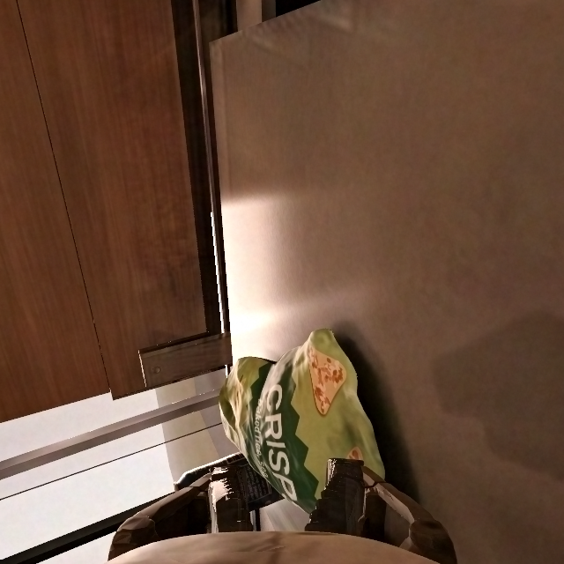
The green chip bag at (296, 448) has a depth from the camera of 11 in.
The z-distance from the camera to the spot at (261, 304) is 17 in.
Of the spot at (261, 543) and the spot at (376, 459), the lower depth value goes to the spot at (261, 543).
